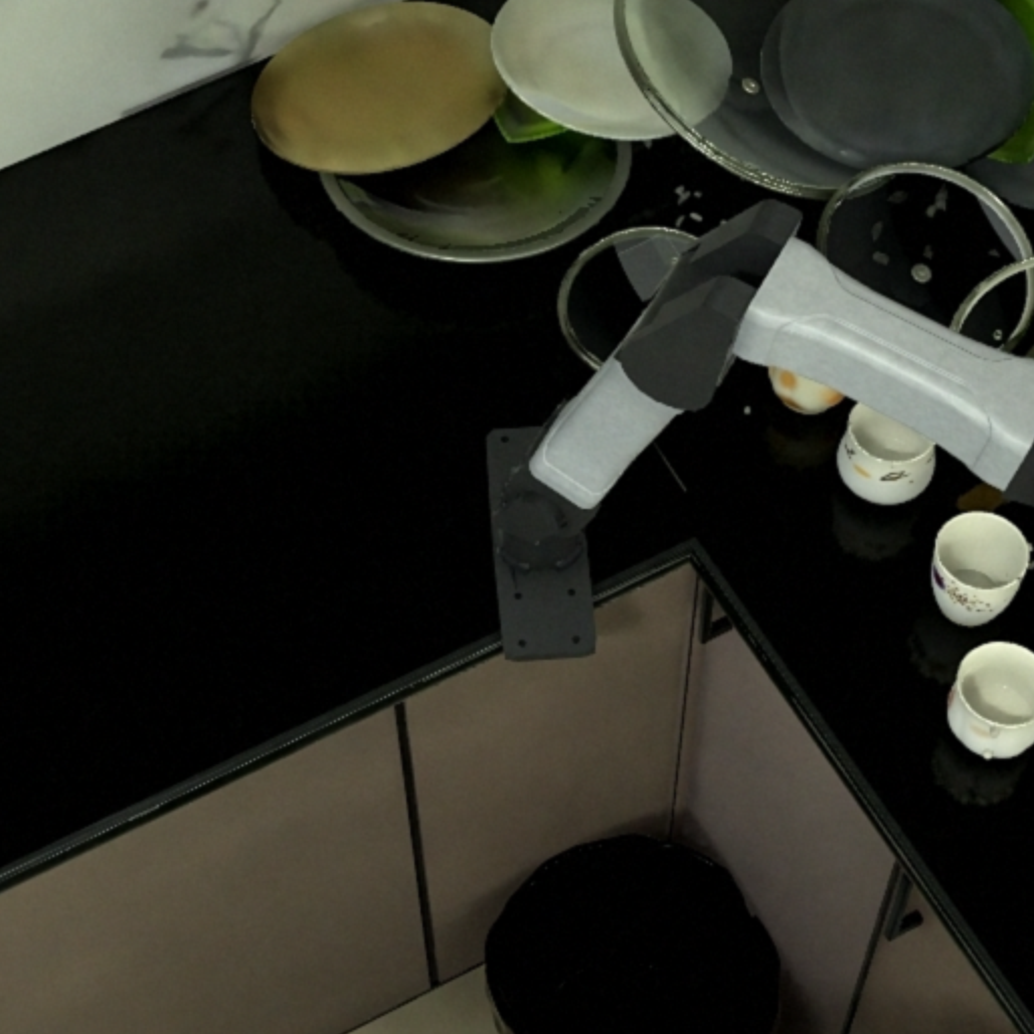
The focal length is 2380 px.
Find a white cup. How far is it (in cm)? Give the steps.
Position in the image: (988, 682)
Edge pixels: (997, 641), (997, 757)
Span in the image = 757 - 641 = 116 px
True span ≈ 8.2 cm
Distance = focal length × true span / span in the image = 2380 × 8.2 / 116 = 168.2 cm
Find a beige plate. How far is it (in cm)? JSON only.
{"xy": [359, 87], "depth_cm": 202.2}
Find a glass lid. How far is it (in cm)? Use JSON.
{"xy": [674, 5], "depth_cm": 197.8}
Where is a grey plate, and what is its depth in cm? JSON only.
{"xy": [857, 99], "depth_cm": 197.9}
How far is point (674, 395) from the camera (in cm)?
147.0
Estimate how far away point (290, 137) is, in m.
1.99
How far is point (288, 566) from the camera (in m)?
1.82
